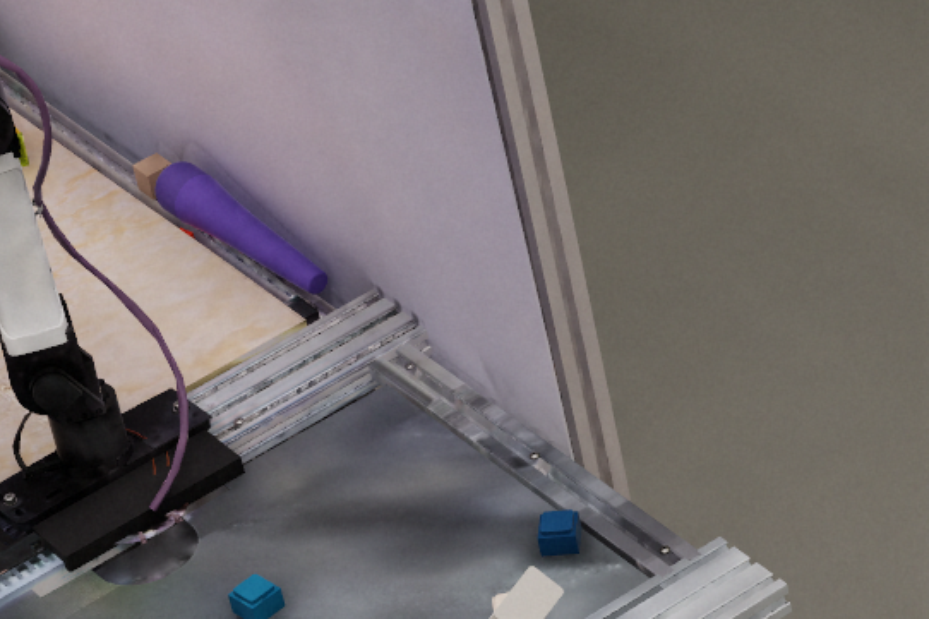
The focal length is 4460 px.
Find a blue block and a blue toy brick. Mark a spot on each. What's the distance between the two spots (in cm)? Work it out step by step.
Blue block: at (249, 602), depth ≈ 367.5 cm
Blue toy brick: at (552, 530), depth ≈ 367.1 cm
Gap across the image ≈ 25.7 cm
Depth gap = 367.5 - 367.1 = 0.4 cm
Distance = √(gap across the image² + depth gap²) = √(25.7² + 0.4²) = 25.7 cm
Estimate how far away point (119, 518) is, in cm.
381.1
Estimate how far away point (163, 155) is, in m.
4.363
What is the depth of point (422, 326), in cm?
398.5
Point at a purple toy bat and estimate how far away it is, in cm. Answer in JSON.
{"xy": [184, 196], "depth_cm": 424.4}
